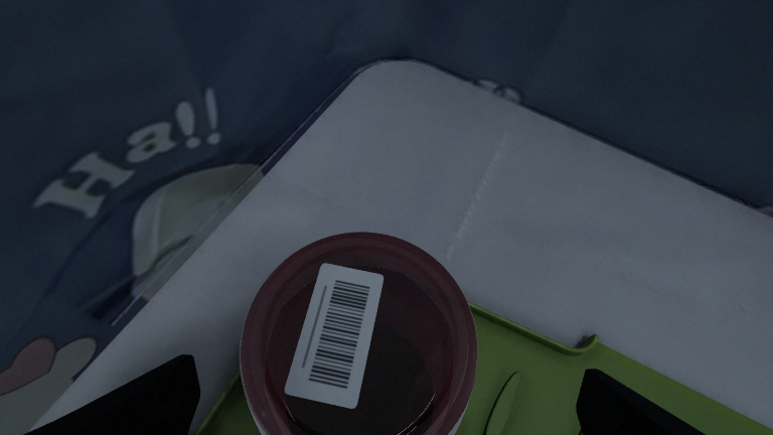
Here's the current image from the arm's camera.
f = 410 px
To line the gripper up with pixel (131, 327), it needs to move 135 mm to the left.
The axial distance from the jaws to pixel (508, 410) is 68 mm.
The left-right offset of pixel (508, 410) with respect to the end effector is 58 mm to the right.
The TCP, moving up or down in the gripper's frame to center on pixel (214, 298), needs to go 48 mm down.
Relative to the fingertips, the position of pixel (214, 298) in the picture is higher.
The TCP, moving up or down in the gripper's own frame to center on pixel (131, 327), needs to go 56 mm down.
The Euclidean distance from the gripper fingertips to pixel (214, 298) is 150 mm.
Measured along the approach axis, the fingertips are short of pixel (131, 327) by 90 mm.
